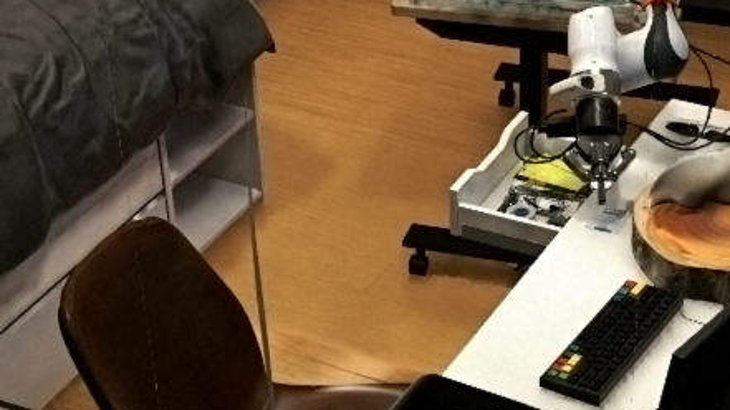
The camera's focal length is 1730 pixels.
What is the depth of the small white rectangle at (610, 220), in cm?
304.1
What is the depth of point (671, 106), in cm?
335.3
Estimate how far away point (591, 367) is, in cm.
266.7
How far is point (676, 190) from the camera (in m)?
2.929
